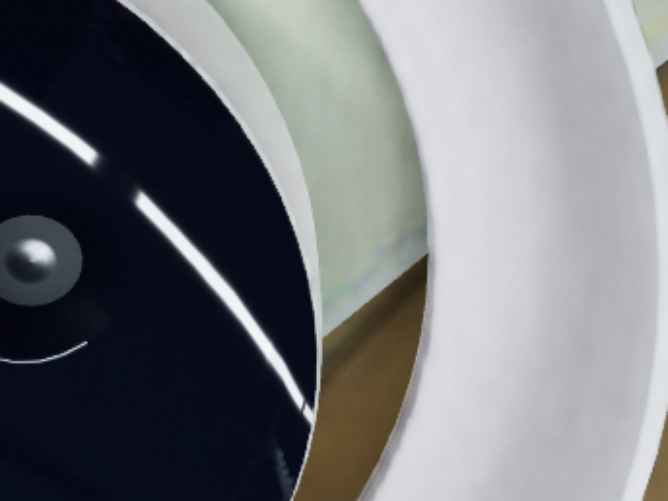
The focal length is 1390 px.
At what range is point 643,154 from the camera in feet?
0.38

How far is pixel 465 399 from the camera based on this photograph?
141mm

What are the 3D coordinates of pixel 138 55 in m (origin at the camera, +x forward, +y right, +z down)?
(0.106, -0.015, -0.015)

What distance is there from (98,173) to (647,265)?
48mm

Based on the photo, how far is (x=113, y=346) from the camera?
0.372 feet

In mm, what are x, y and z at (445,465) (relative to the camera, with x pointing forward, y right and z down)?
(144, 12, 22)

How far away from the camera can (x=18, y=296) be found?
0.370 feet

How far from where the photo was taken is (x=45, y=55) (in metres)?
0.10

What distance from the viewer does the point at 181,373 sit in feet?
0.38

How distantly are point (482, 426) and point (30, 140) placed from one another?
59mm

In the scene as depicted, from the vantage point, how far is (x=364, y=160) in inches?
5.70

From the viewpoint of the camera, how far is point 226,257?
113 millimetres

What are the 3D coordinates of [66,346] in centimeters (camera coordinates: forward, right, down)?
(11.3, -2.1, 0.8)

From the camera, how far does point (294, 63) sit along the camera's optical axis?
139 millimetres

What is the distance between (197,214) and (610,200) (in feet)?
0.12
